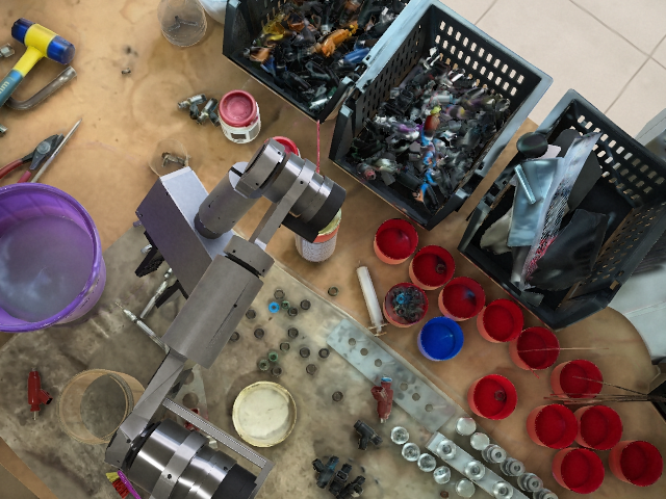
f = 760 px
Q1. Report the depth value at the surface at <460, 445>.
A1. 38.8 inches

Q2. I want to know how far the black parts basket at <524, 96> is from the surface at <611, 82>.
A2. 48.9 inches

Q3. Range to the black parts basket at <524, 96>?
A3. 39.8 inches

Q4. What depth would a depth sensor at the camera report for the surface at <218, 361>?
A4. 39.1 inches

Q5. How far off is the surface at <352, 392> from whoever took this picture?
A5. 39.1 inches

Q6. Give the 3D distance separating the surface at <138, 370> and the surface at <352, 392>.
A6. 10.9 inches

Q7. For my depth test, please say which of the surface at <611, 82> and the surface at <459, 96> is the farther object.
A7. the surface at <611, 82>

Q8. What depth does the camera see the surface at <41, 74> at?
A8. 42.0 inches

